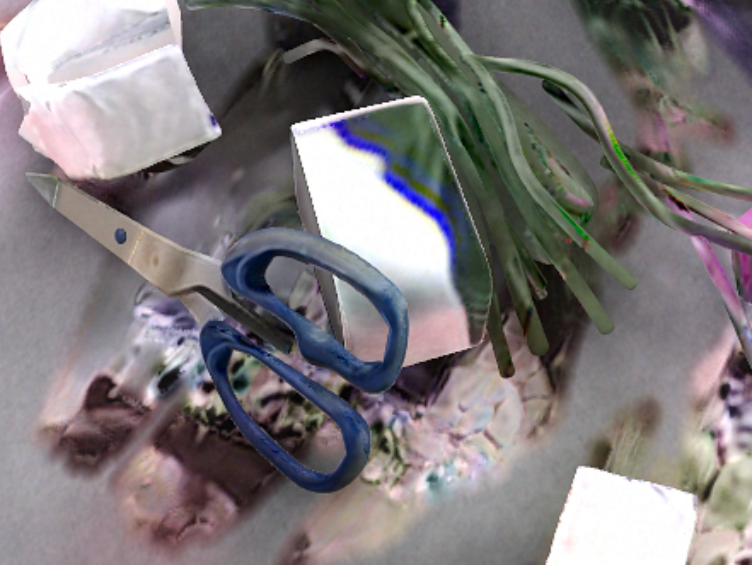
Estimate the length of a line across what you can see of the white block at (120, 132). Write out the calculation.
Actual size ≈ 3.8 cm
Edges: (103, 71), (132, 174)
Size in pixels = √((132 - 103)² + (174 - 71)²) = 107 px
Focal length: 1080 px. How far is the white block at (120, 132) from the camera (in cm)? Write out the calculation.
Depth = focal length · actual size / size in pixels = 1080 · 3.8 / 107 = 38.4 cm
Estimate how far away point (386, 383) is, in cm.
33.8
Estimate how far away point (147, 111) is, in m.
0.39
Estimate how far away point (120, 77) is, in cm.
38.0
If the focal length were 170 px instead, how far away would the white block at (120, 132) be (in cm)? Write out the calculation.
Depth = focal length · actual size / size in pixels = 170 · 3.8 / 107 = 6.0 cm
